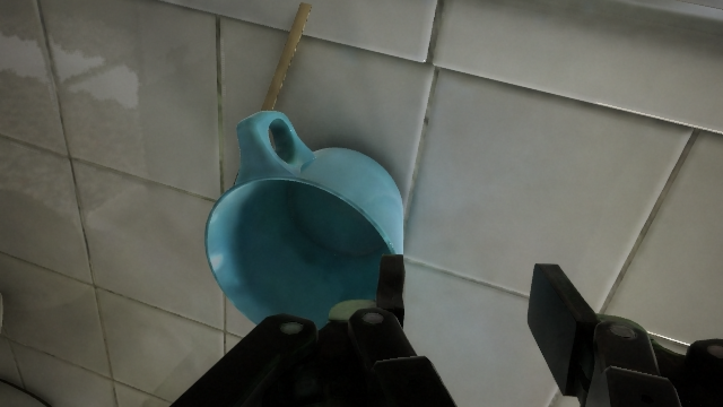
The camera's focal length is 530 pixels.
In terms of distance to the camera, between the thin wooden stick at 297,31 and the spot at 19,2 the larger belongs to the spot at 19,2.
Of the two, the spot at 26,120 and the spot at 372,45, the farther is the spot at 26,120.
The spot at 101,79 lies at a distance from the thin wooden stick at 297,31 of about 0.132 m.
Comparing the spot at 151,16 and the spot at 695,1, the smaller distance from the camera belongs to the spot at 151,16.
The direct distance between the spot at 151,16 and the spot at 71,127 works out to 0.104 m.
From the lens, the spot at 101,79 is about 0.304 m away.
The spot at 71,127 appears at a camera distance of 0.330 m.
